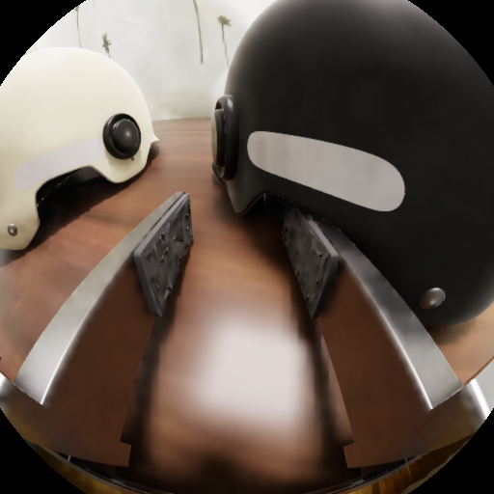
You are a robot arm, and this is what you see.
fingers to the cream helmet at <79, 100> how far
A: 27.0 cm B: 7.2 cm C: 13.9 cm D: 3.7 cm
C

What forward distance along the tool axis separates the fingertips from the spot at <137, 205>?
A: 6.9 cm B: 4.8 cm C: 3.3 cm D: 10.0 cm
C

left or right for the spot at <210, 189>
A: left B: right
A

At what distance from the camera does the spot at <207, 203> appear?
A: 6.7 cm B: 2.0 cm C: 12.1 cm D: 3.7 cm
C

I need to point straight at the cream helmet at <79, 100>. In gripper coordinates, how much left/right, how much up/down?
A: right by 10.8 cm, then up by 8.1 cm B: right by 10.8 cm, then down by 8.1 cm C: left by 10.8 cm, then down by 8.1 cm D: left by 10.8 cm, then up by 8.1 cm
D

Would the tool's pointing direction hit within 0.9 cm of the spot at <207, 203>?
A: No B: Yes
A

